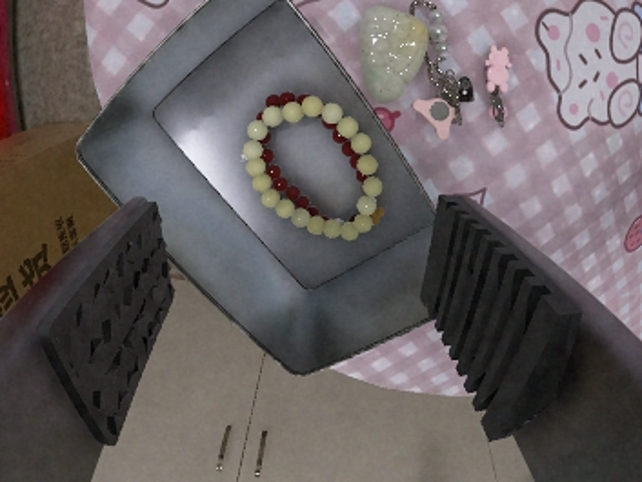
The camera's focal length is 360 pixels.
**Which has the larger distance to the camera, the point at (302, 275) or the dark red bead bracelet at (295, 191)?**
point at (302, 275)

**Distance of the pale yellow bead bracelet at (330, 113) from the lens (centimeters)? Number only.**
15.0

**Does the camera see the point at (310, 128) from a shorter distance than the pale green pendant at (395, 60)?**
no

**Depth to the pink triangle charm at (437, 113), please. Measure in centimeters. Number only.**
16.0

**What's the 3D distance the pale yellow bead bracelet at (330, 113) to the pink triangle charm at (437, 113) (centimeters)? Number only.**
5.4

